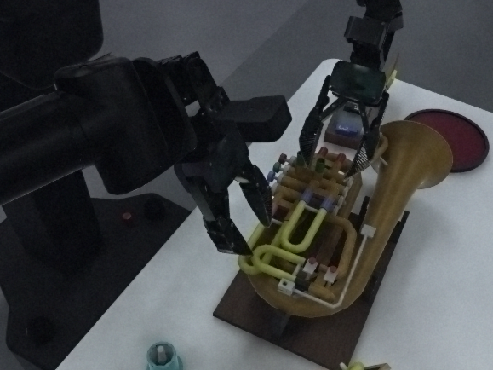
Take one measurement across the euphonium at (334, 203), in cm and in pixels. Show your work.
True size ≈ 22.9 cm
Opposite edges: (276, 161), (387, 242)
Apparent size = √((387 − 276)² + (242 − 161)²) = 137 px
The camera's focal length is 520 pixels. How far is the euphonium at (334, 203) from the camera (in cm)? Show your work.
Depth = focal length × true size / apparent size = 520 × 22.9 / 137 = 86.9 cm
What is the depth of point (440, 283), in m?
0.912
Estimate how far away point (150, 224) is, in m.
1.567
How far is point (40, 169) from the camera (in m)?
0.468
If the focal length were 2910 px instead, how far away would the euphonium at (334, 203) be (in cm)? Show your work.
Depth = focal length × true size / apparent size = 2910 × 22.9 / 137 = 486.4 cm
